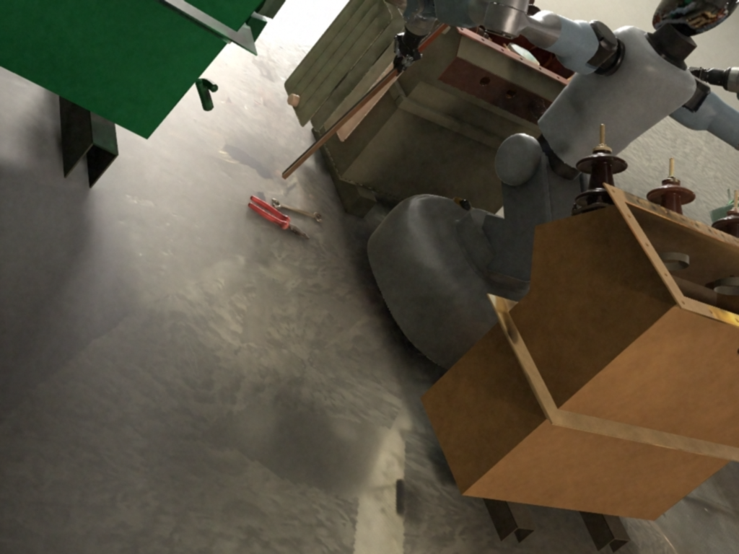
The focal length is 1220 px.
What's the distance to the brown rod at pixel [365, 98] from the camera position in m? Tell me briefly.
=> 3.4 meters.
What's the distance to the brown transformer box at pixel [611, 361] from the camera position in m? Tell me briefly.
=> 2.7 meters.
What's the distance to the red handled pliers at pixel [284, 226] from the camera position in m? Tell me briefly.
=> 3.4 meters.
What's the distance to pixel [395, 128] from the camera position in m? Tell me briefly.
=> 3.6 meters.
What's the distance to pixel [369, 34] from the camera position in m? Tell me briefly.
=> 3.4 meters.
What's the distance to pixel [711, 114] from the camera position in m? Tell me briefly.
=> 3.3 meters.
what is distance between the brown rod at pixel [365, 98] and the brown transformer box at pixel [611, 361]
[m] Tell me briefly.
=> About 1.1 meters.
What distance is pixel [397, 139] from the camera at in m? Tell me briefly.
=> I'd estimate 3.6 meters.
